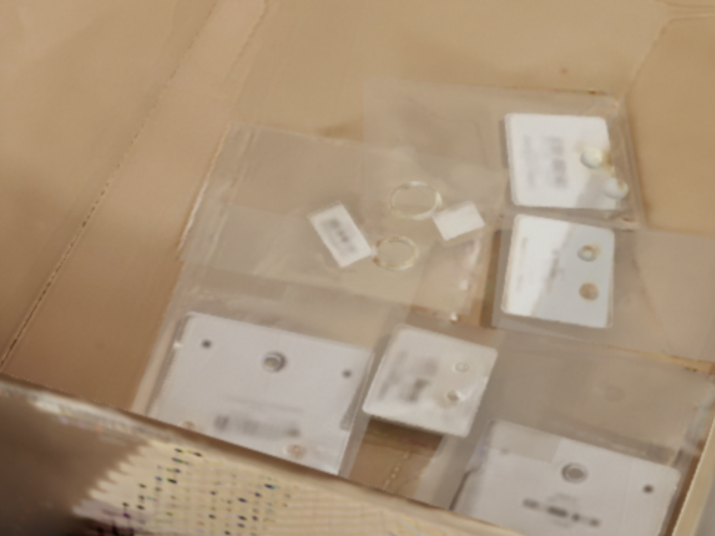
Prompt: In this photo, does the point at (107, 514) lie less than 130cm from the point the shot was taken from? True or false?
Response: true

Prompt: How far off is the small packet @ (424, 363) from whoever took this picture? Give it in cm.
Response: 97.8cm

Prompt: Q: distance between the point at (480, 462) and the small packet @ (424, 363)? Give it in cm.
Response: 3.7cm

